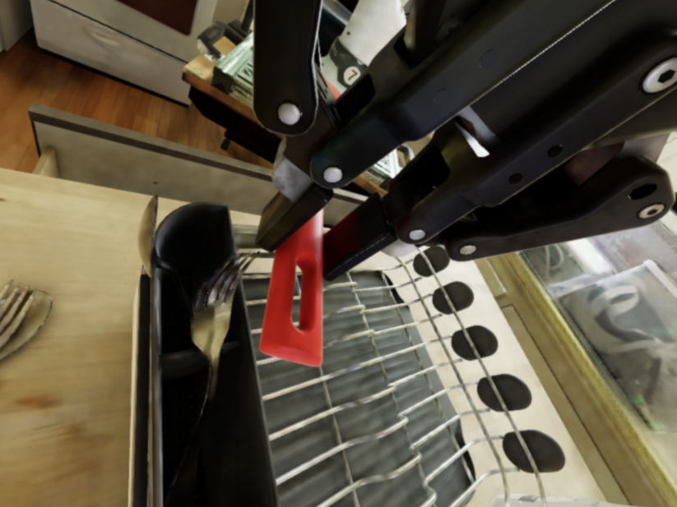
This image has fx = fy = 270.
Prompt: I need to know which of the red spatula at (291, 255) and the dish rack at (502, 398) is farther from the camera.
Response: dish rack

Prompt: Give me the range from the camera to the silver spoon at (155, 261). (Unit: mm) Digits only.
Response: 153

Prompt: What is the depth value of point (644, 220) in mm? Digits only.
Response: 88

